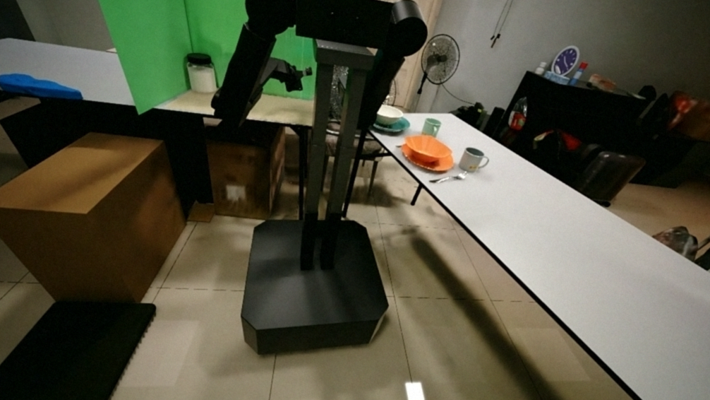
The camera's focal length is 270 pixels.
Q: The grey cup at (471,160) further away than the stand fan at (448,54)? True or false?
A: False.
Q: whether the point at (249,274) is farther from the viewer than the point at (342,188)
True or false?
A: True.
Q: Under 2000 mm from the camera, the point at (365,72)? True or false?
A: True.
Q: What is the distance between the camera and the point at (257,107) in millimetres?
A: About 1370 mm.
